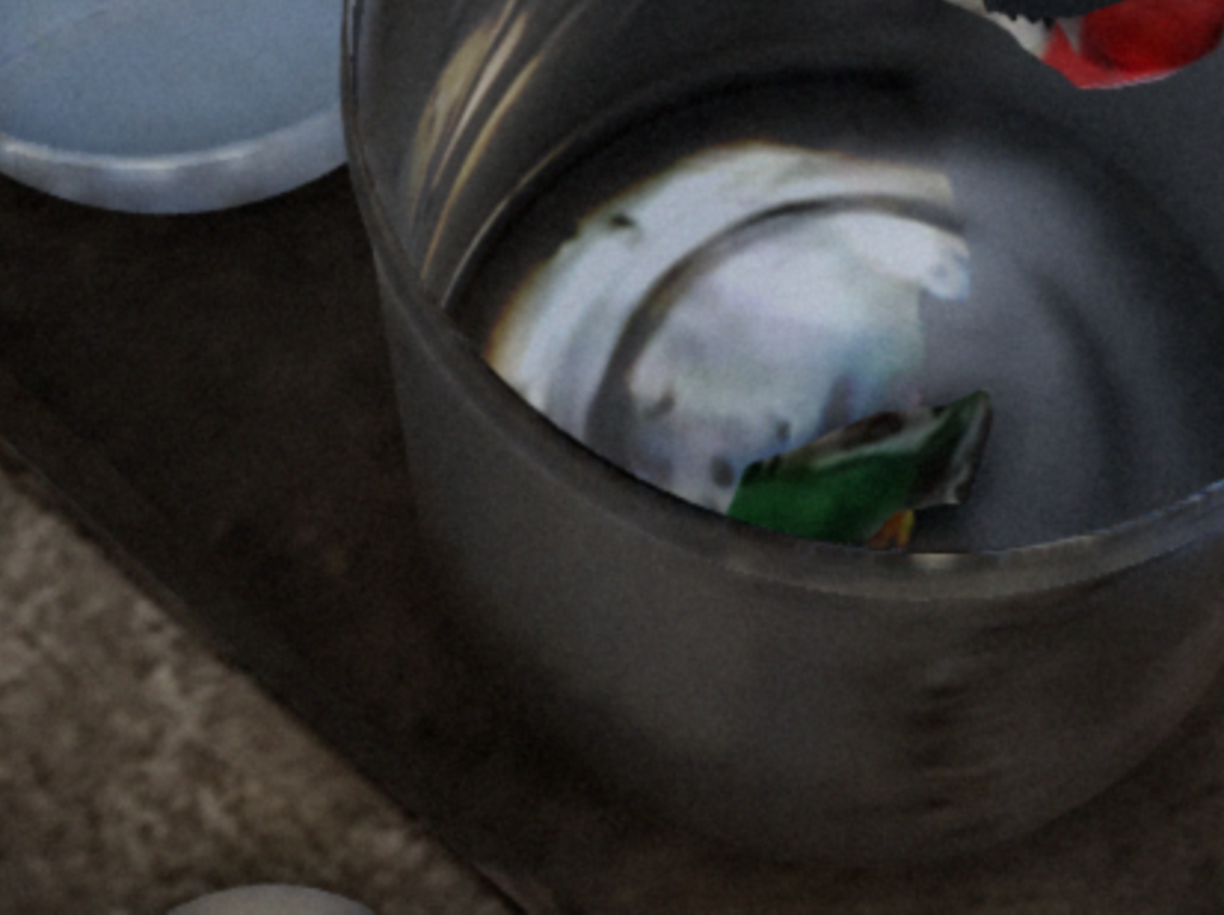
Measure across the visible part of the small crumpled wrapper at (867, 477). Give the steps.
Actual span ≈ 2.0 cm
Endpoints: (846, 426), (886, 523)
Span in pixels = √((886 - 846)² + (523 - 426)²) = 105 px
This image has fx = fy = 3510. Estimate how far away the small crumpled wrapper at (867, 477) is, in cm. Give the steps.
Depth = focal length × actual span / span in pixels = 3510 × 2.0 / 105 = 66.9 cm
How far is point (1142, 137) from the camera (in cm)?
69.2
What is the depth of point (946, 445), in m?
0.668
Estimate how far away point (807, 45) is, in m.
0.709
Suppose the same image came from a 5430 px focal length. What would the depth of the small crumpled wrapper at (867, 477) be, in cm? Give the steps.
Depth = focal length × actual span / span in pixels = 5430 × 2.0 / 105 = 103.4 cm
